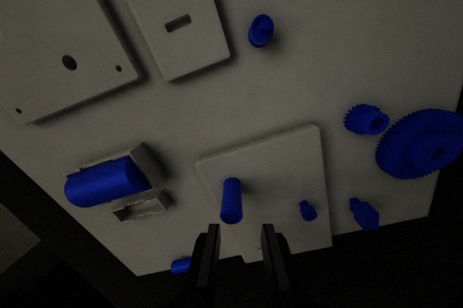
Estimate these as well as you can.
Up or down, in the image from the gripper's camera, to point the fingers at the blue thick cylinder @ (99, 192)? up
How far must the fingertips go to be at the blue block @ (363, 217) (centimeters)? No need to be exact. Just the number. 12
Along the gripper's forward direction, how far do the fingertips have left to the blue cylinder @ (234, 209) (centimeters)? No need to be exact. Just the number. 1
